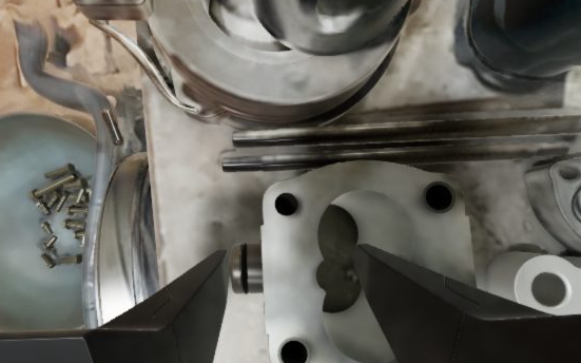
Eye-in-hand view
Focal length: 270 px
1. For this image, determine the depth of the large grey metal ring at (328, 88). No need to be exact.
0.17 m
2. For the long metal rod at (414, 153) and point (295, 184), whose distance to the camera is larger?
the long metal rod at (414, 153)
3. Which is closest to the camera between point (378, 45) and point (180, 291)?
point (180, 291)
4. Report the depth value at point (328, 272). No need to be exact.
0.19 m
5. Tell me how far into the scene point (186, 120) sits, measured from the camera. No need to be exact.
0.19 m
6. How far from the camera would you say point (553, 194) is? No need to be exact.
0.19 m
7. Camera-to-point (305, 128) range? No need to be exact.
0.19 m
